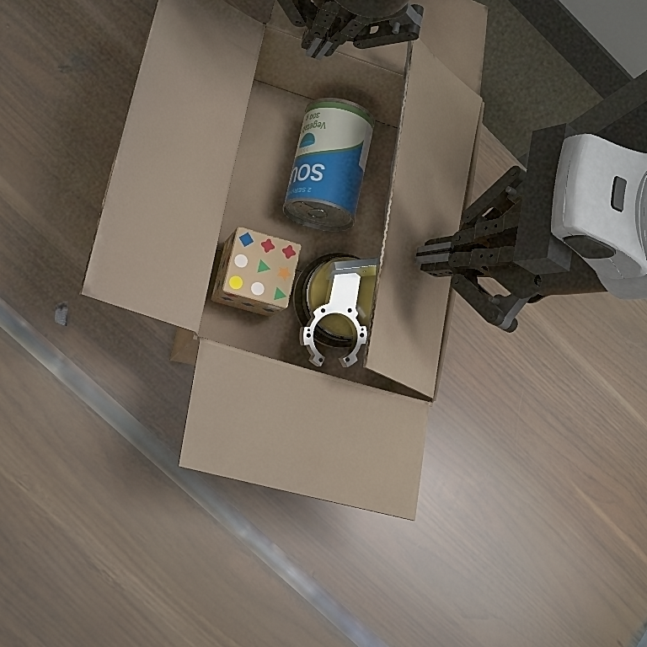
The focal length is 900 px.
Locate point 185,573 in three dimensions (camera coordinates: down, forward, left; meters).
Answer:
(0.213, 0.766, 0.117)

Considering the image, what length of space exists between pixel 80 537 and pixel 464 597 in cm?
35.3

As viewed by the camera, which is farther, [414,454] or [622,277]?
[414,454]

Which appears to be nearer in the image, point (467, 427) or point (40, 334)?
point (40, 334)

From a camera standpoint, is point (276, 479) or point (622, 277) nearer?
point (622, 277)

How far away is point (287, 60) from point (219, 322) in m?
0.24

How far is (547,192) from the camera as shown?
1.831ft

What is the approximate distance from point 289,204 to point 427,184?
0.13 metres

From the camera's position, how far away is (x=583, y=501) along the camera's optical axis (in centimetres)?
89.1

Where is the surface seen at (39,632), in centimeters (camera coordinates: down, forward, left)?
(24.8, 72.4, 22.9)

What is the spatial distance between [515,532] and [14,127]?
0.59 m

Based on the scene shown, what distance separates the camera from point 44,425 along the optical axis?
2.467ft

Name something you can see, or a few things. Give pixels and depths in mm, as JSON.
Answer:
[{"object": "cube", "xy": [259, 280], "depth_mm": 759}, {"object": "can", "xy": [323, 138], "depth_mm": 797}]

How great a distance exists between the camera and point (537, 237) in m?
0.55

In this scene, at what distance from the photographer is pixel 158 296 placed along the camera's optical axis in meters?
0.67

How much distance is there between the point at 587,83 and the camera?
6.760 ft

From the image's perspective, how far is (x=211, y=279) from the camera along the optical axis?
80.6 cm

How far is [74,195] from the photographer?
793mm
